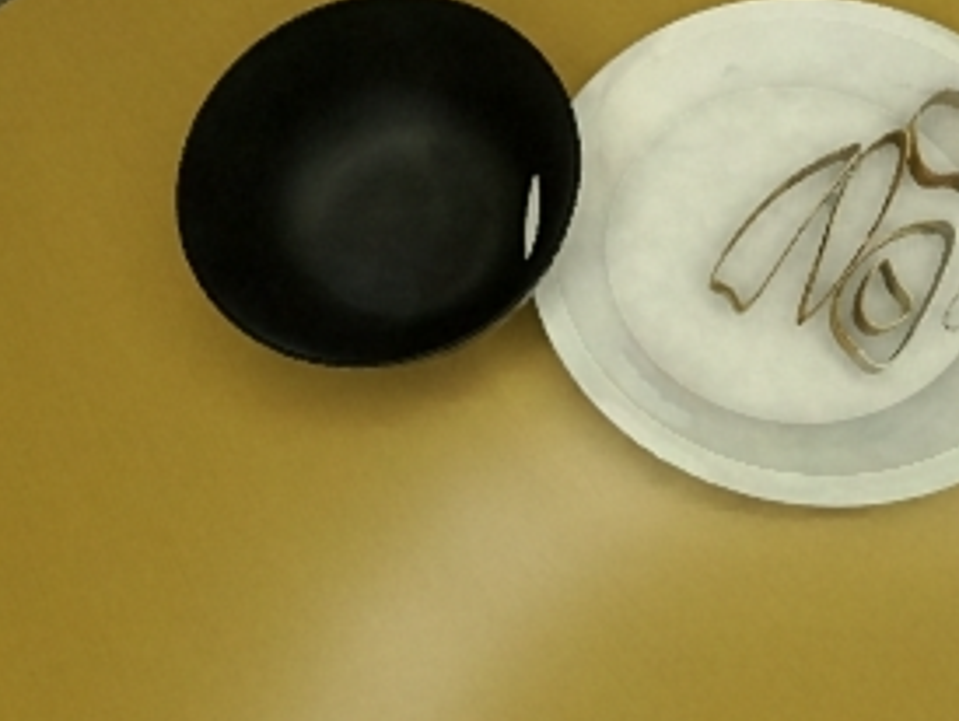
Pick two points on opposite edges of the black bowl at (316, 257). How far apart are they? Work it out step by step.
Actual span ≈ 17.3 cm
Opposite edges: (178, 180), (581, 180)
Span in the image = 581 - 178 = 403 px
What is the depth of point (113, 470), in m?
0.388
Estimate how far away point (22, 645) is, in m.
0.368
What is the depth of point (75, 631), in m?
0.366
